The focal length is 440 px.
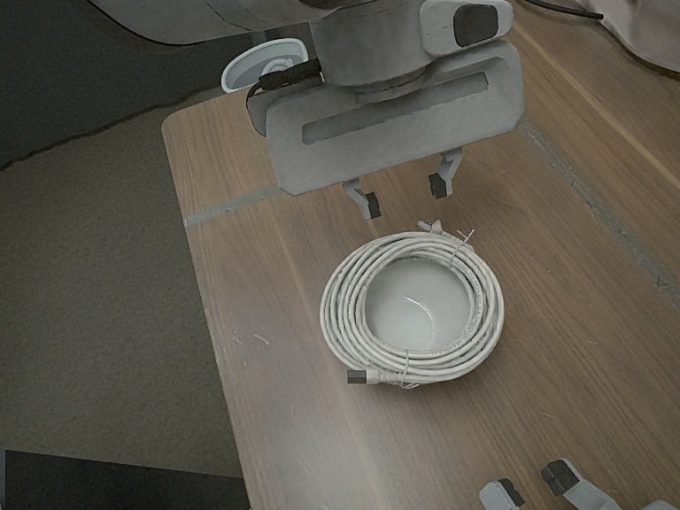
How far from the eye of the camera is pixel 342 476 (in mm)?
403

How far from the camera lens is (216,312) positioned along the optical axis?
50.0 cm

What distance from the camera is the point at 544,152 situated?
55.3 cm

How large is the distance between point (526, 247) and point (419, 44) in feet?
0.967

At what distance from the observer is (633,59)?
0.611m

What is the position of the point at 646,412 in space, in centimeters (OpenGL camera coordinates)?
(28.0, -14.3, -39.9)

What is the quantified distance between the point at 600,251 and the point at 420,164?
0.232 meters

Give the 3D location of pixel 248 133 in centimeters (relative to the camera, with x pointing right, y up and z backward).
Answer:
(-13.2, 17.6, -63.2)

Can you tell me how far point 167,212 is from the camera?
1.701m

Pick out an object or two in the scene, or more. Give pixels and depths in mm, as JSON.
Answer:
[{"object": "white ethernet cable", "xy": [445, 359], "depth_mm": 351}]

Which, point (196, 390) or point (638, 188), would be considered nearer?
point (638, 188)

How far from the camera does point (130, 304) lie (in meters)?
1.522

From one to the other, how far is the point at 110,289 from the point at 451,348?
1.512 meters

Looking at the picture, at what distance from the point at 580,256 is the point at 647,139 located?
0.650ft

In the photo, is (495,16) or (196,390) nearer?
(495,16)

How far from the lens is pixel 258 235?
54.4 centimetres

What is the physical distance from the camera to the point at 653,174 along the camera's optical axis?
51.8 centimetres

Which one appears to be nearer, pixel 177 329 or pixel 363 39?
pixel 363 39
